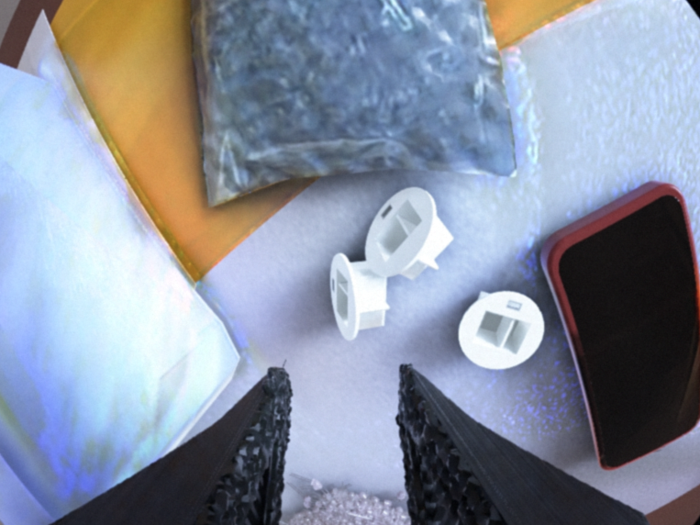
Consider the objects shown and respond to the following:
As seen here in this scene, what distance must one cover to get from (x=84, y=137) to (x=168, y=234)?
87mm

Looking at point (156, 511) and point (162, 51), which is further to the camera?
point (162, 51)

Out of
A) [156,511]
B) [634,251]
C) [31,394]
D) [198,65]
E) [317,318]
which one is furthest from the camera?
[317,318]

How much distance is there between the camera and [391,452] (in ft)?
0.565

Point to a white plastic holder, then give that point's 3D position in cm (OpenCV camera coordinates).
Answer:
[359,286], at (0.3, 0.8, 12.0)

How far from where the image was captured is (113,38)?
0.447 ft

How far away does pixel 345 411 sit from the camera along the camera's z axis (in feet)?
0.557

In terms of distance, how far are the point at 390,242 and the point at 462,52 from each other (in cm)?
7.1

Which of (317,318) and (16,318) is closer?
(16,318)

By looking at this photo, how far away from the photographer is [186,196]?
154 mm

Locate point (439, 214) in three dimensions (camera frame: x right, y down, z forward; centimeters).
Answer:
(3.3, -1.8, 12.5)

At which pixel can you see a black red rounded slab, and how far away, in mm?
(605, 278), 100 mm

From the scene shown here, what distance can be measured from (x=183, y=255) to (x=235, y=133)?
7.5 centimetres

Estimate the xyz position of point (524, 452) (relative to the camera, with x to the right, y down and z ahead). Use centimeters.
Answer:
(2.9, 3.2, 4.7)

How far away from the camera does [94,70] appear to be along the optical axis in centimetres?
14.6

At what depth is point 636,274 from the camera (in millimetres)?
96

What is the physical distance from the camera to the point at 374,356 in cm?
15.3

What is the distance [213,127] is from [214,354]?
0.101 metres

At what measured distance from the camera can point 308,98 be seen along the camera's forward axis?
10.4 centimetres
